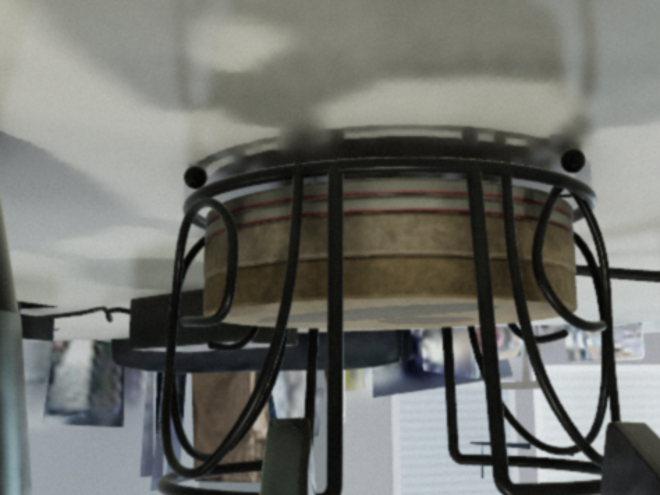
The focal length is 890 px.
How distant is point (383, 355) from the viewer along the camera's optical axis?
1050mm

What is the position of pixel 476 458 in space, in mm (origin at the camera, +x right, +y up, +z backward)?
(47, -67, -288)

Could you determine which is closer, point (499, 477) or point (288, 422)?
point (288, 422)

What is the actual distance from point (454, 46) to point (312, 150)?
0.07 m

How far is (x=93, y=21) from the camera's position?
14.4 cm

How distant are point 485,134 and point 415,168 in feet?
0.08

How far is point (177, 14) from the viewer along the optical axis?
14.2 centimetres

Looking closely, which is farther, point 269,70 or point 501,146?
point 501,146

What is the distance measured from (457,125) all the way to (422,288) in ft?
0.13

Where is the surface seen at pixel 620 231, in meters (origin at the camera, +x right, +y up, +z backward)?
(0.112, 0.006, -0.344)

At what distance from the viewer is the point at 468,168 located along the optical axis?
197 mm

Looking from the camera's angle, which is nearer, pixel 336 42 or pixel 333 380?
pixel 336 42

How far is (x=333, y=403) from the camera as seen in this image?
0.624ft

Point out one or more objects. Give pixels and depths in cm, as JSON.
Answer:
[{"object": "round wire holder", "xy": [577, 189], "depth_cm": 21.7}]

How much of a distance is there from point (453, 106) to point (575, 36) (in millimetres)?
41

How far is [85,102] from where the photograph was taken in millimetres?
185

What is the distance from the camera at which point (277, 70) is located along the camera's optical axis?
167mm

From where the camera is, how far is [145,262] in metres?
0.41
